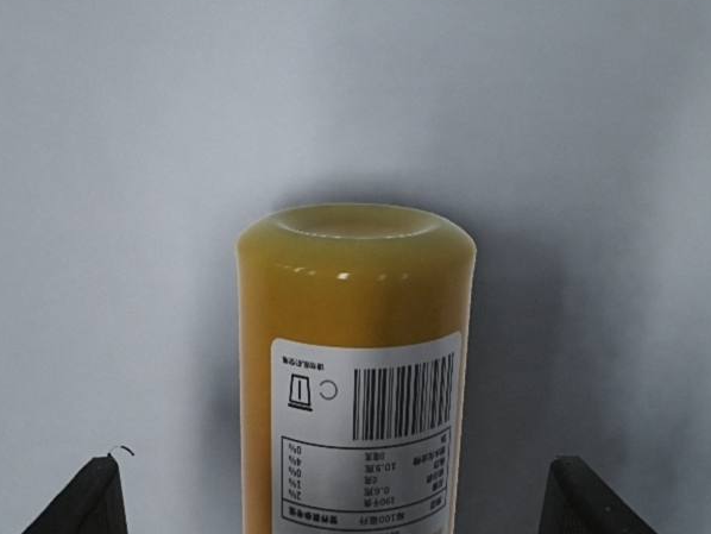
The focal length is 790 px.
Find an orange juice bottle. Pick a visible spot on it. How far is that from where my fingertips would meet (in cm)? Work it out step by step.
Where the fingertips would meet: pixel (331, 494), depth: about 15.4 cm
Orange juice bottle: pixel (373, 416), depth: about 16.3 cm
Ahead = object depth - fingertip depth = 16.3 - 15.4 = 0.9 cm
Right of the fingertips: about 0.9 cm
Down from the fingertips: about -1.4 cm
Straight-line distance = sqrt(ahead^2 + right^2 + down^2) = sqrt(0.9^2 + 0.9^2 + (-1.4)^2) = 1.9 cm
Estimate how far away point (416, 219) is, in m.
0.18
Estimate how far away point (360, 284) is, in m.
0.15
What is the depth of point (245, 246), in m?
0.17
